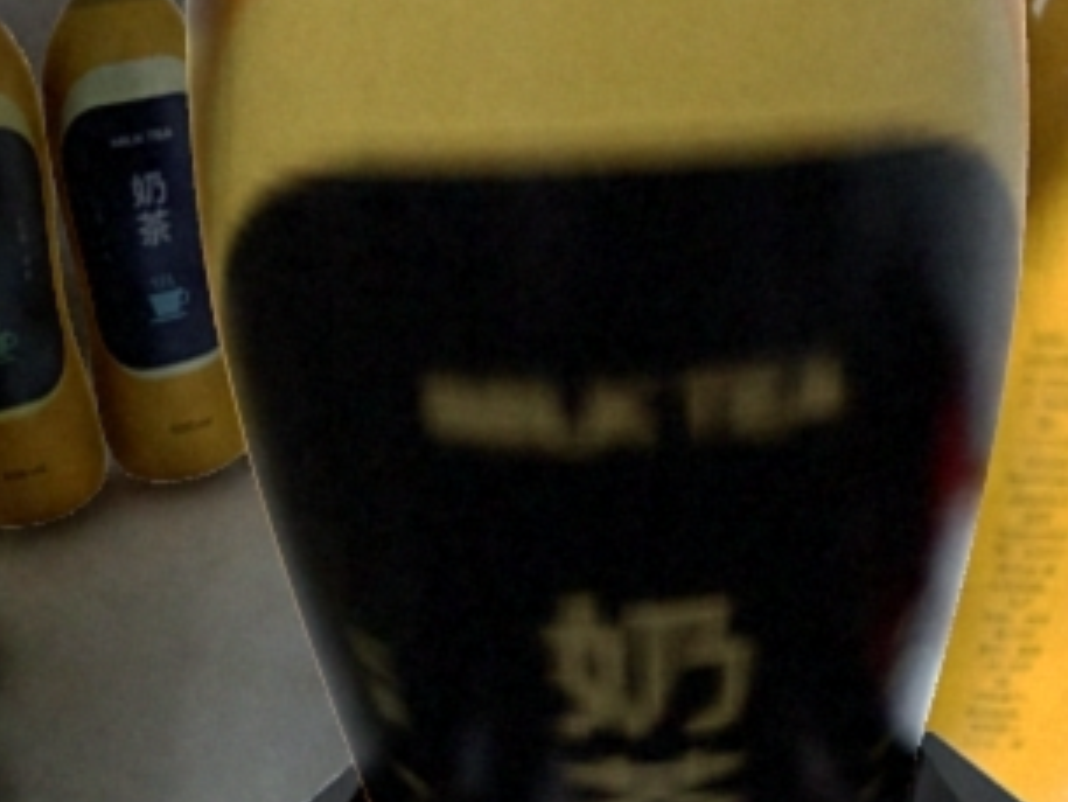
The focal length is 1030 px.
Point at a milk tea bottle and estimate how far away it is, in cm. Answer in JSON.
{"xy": [660, 369], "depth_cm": 5.6}
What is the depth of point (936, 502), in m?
0.070
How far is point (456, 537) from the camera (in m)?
0.062
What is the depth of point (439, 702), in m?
0.071
